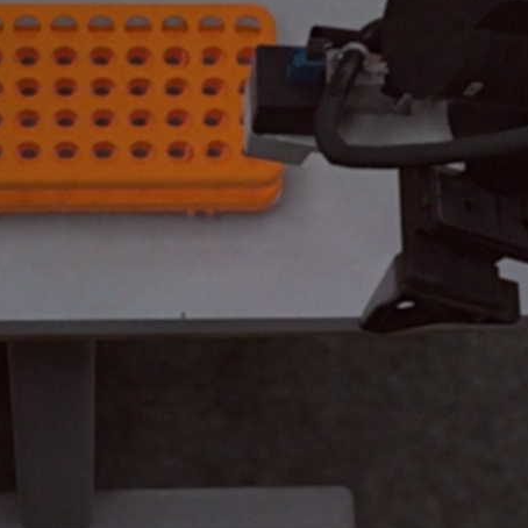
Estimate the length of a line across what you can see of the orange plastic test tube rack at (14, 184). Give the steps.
True size ≈ 13.3 cm
Edge pixels: (82, 213), (83, 3)
Size in the image = sqrt((83 - 82)^2 + (213 - 3)^2) = 210 px
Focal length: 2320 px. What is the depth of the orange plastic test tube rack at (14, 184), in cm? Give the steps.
Depth = focal length * true size / size in the image = 2320 * 13.3 / 210 = 146.9 cm
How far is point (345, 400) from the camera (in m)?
2.03
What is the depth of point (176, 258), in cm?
141.0
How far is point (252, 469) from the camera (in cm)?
199.2
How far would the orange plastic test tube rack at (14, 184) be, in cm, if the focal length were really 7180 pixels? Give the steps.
Depth = focal length * true size / size in the image = 7180 * 13.3 / 210 = 454.7 cm
